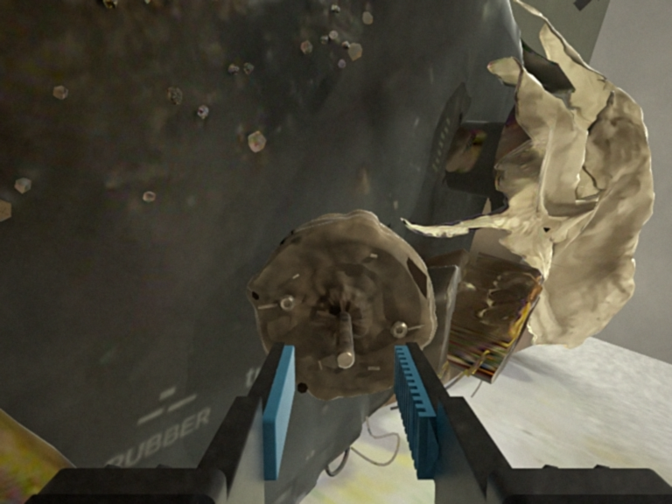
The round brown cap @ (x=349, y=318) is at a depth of 20 centimeters.
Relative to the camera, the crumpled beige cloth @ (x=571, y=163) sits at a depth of 36 centimeters.
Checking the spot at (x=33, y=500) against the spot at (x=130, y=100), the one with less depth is the spot at (x=33, y=500).
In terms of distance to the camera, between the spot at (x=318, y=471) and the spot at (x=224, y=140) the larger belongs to the spot at (x=318, y=471).
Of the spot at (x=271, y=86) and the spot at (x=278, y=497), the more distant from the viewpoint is the spot at (x=278, y=497).
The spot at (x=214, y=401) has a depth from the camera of 25 centimeters.
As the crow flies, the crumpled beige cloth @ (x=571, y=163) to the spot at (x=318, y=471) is 30 centimeters.
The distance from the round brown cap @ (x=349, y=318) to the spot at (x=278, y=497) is 17 centimeters.
